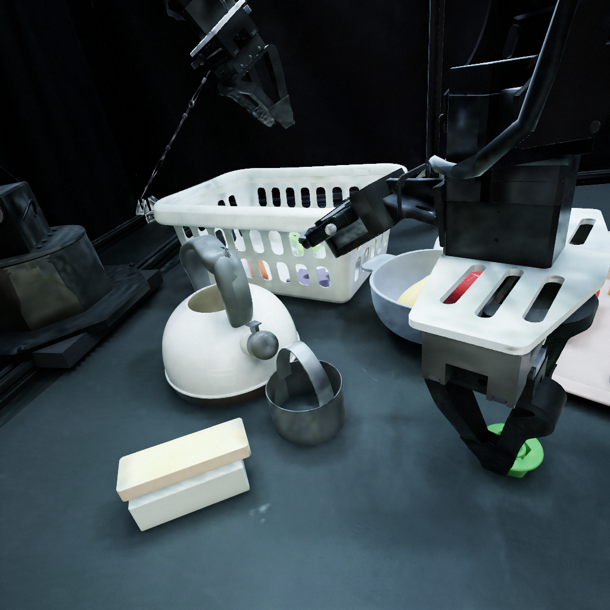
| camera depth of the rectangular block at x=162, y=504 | 22.8 cm |
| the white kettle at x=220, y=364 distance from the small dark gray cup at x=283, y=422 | 6.9 cm |
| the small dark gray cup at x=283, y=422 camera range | 26.6 cm |
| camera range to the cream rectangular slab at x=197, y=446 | 24.0 cm |
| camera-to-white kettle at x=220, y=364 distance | 29.9 cm |
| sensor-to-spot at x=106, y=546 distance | 22.8 cm |
